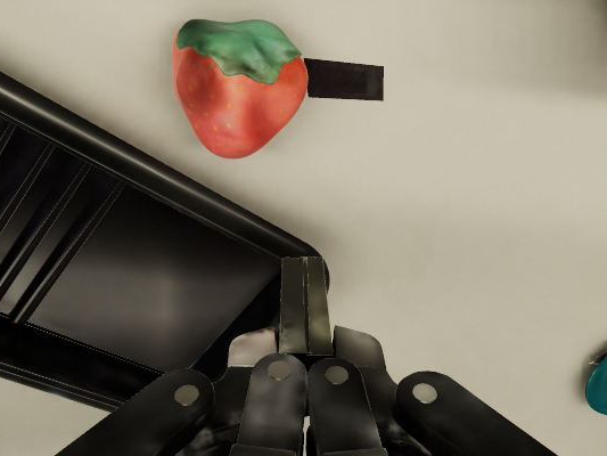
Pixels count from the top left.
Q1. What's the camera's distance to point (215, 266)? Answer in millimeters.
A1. 317

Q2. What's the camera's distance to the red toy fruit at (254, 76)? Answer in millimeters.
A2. 215

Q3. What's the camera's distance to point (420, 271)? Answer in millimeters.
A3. 347

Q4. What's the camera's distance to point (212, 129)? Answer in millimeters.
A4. 231

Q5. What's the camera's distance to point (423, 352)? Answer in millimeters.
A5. 391

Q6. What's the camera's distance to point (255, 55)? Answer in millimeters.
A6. 217

